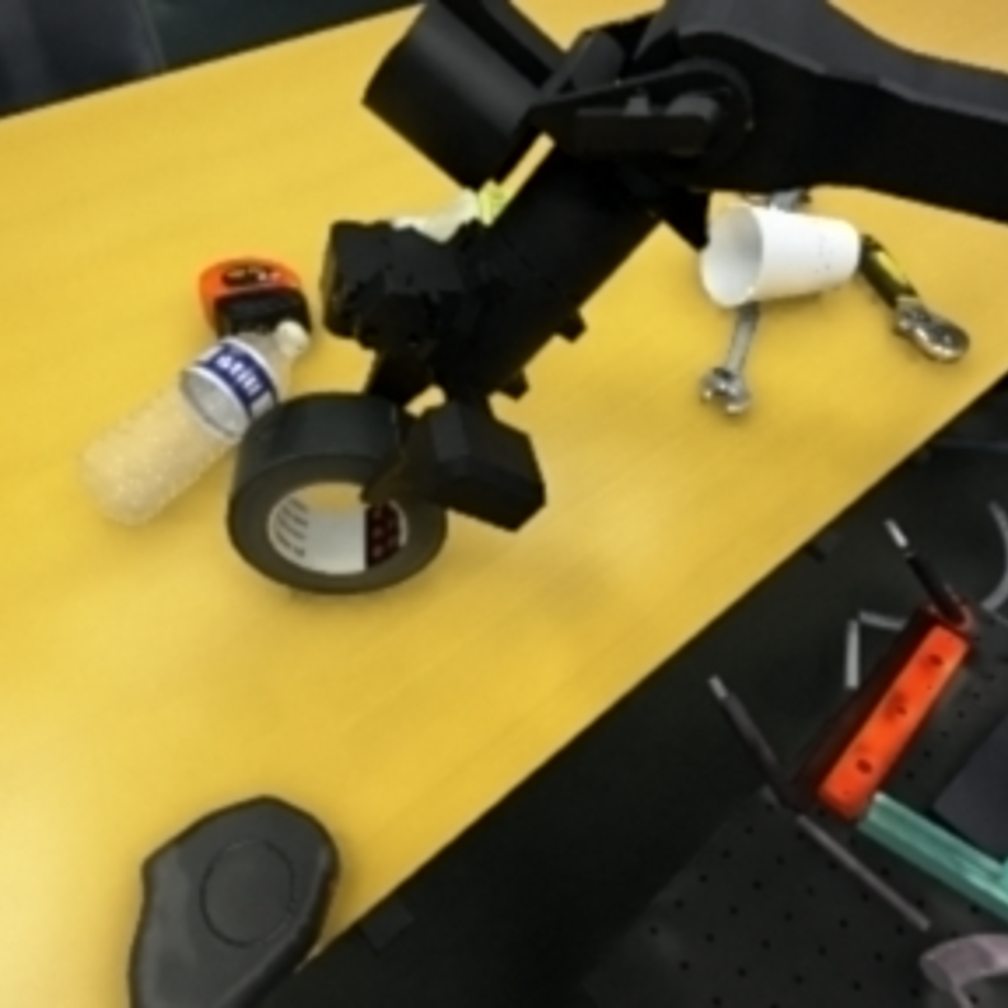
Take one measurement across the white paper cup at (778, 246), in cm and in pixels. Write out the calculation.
Actual size ≈ 7.0 cm
Edges: (778, 210), (778, 297)
Apparent size = 297 - 210 = 87 px
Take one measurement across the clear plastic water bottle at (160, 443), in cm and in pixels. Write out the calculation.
Actual size ≈ 18.7 cm
Edges: (91, 503), (289, 334)
Apparent size = sqrt((289 - 91)^2 + (503 - 334)^2) = 260 px
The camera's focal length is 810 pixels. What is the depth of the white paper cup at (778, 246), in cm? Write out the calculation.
Depth = focal length * actual size / apparent size = 810 * 7.0 / 87 = 65.2 cm
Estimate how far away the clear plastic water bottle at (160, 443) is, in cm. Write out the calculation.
Depth = focal length * actual size / apparent size = 810 * 18.7 / 260 = 58.3 cm
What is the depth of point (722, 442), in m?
0.615
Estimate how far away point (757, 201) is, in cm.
83.7
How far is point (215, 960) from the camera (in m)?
0.358
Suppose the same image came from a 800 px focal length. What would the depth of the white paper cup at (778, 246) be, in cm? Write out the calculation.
Depth = focal length * actual size / apparent size = 800 * 7.0 / 87 = 64.4 cm
